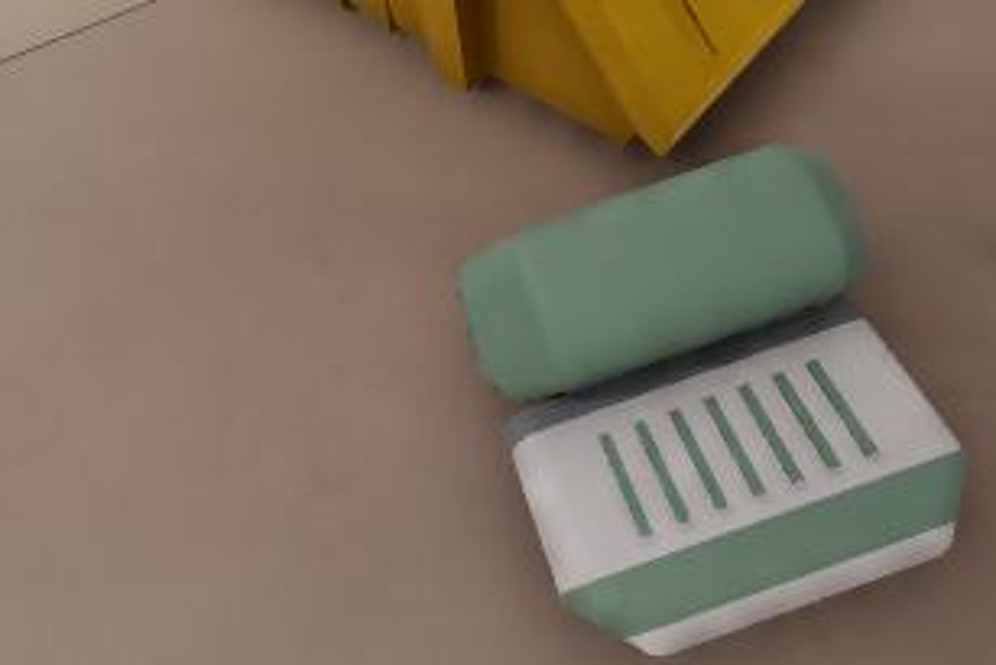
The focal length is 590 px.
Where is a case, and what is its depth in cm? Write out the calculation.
Location: (679, 497)
Edges: (640, 188), (792, 609)
Span in the image = √((792 − 640)² + (609 − 188)²) = 448 px
Physical span ≈ 5.0 cm
Distance = focal length × physical span / span in the image = 590 × 5.0 / 448 = 6.6 cm
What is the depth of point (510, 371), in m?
0.072
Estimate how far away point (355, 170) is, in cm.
13.5
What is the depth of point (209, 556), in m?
0.097
